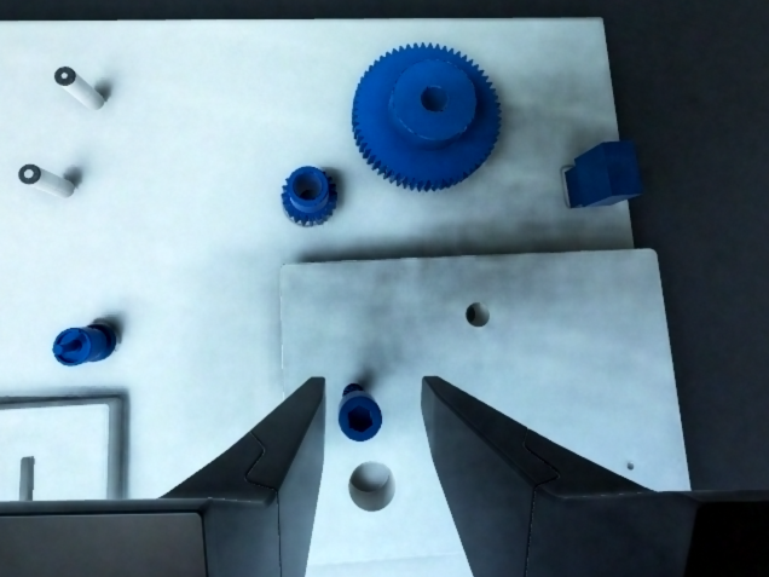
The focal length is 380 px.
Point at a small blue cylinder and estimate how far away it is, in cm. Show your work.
Position in the image: (71, 351)
Edges: (52, 350), (115, 339)
Apparent size = √((115 − 52)² + (350 − 339)²) = 64 px
True size ≈ 2.2 cm
Distance from the camera = focal length × true size / apparent size = 380 × 2.2 / 64 = 13.1 cm
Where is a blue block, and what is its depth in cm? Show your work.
Position in the image: (620, 173)
Edges: (596, 145), (607, 205)
Apparent size = √((607 − 596)² + (205 − 145)²) = 61 px
True size ≈ 2.4 cm
Distance from the camera = focal length × true size / apparent size = 380 × 2.4 / 61 = 15.0 cm
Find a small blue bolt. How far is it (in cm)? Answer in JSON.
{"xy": [354, 402], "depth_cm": 10.9}
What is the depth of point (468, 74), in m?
0.159
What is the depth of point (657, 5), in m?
0.186
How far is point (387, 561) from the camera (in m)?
0.144
